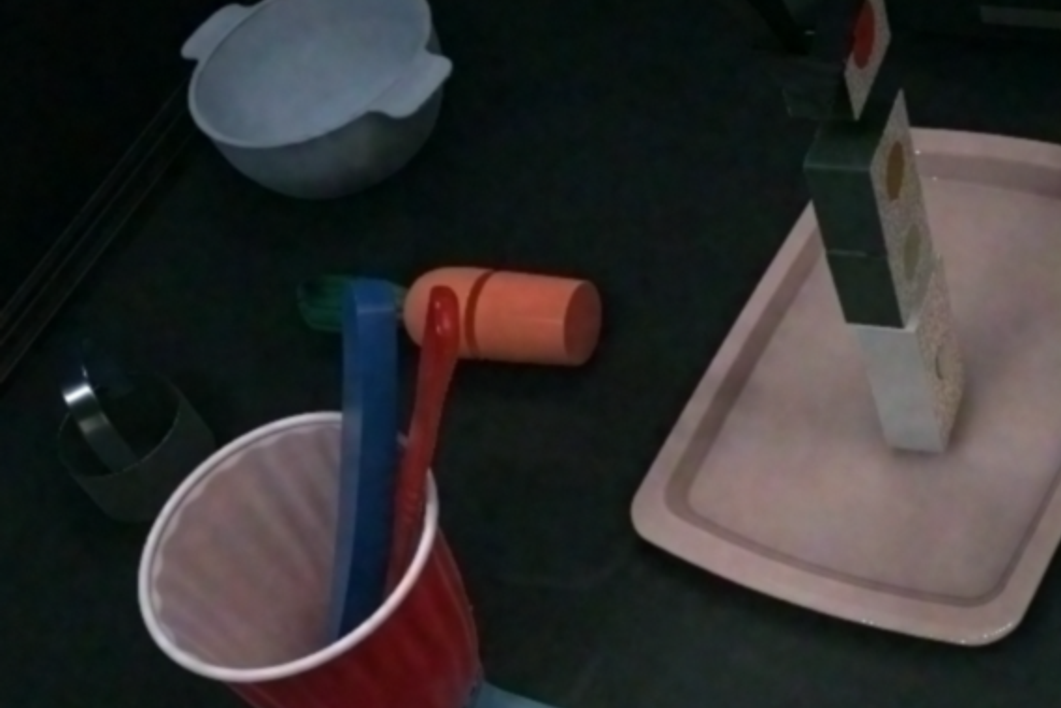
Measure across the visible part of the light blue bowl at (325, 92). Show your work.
True size ≈ 11.5 cm
Opposite edges: (200, 128), (440, 50)
Size in pixels = sqrt((440 - 200)^2 + (128 - 50)^2) = 252 px
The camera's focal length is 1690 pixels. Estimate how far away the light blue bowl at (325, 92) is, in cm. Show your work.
Distance from the camera = focal length * true size / size in pixels = 1690 * 11.5 / 252 = 77.1 cm
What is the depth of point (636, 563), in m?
0.622
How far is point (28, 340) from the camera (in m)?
0.790
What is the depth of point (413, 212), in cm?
77.9
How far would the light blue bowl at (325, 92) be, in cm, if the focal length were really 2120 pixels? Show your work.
Distance from the camera = focal length * true size / size in pixels = 2120 * 11.5 / 252 = 96.7 cm
